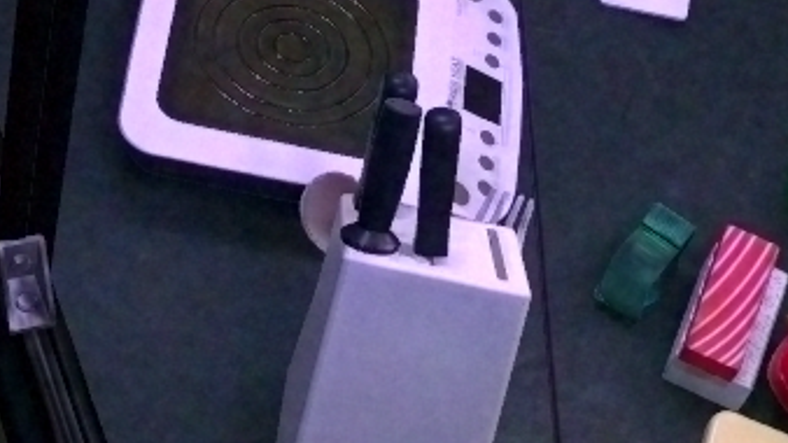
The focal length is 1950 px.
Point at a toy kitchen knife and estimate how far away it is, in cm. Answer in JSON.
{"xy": [432, 164], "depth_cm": 70.3}
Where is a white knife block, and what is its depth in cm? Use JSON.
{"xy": [383, 339], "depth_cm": 71.4}
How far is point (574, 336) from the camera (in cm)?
87.1
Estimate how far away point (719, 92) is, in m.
0.980
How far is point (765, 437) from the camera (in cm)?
72.2
